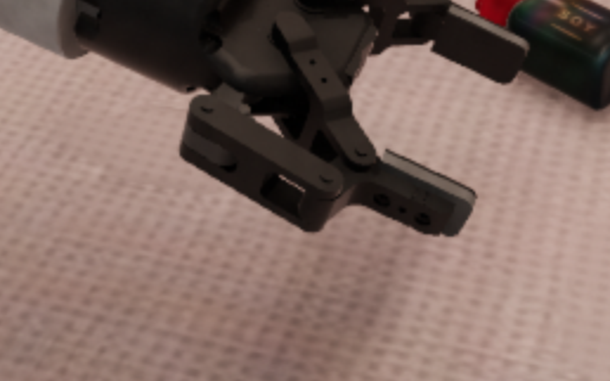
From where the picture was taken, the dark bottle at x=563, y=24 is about 55.4 centimetres away.
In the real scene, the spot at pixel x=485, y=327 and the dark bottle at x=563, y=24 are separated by 18.3 centimetres, point to point.
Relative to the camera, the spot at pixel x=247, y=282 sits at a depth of 51.0 centimetres.
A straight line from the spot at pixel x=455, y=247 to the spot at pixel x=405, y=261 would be 2.6 centimetres long.
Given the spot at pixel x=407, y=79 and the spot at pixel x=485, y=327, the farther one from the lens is the spot at pixel x=407, y=79.
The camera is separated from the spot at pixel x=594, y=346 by 45.4 centimetres.
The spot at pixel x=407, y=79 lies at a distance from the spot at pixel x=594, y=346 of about 21.5 centimetres.
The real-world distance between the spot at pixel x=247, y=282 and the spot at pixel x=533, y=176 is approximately 15.8 centimetres.
